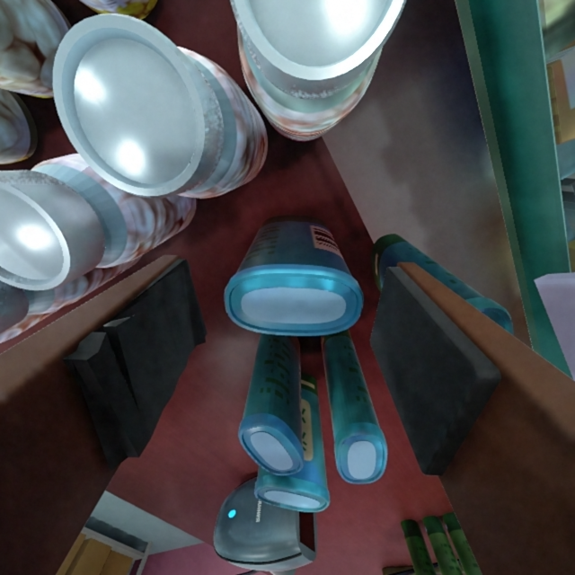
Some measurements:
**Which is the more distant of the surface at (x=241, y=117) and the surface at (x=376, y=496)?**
the surface at (x=376, y=496)

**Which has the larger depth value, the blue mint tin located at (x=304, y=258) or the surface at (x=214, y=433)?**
the surface at (x=214, y=433)

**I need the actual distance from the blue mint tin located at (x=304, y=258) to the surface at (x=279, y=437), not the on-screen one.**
3.0in

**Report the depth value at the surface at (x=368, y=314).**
6.4in

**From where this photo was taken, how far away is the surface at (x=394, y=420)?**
8.4in

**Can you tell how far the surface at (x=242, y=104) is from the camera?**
2.6in

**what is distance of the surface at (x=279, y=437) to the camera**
3.9in

